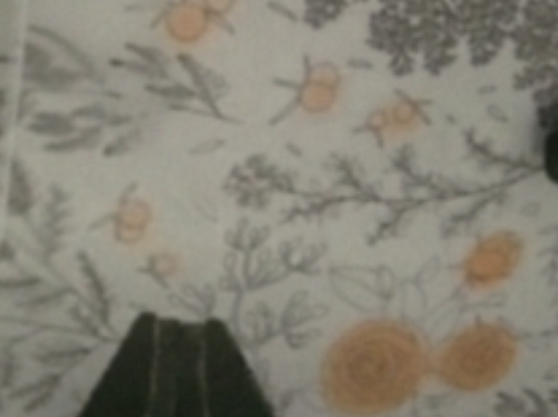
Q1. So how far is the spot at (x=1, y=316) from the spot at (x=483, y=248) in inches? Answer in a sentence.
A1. My estimate is 6.4 in.

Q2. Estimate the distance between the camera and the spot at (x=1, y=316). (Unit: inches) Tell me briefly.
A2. About 8.6 in from the camera.

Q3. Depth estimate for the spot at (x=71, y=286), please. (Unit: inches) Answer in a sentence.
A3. The camera is 8.8 in from the spot at (x=71, y=286).

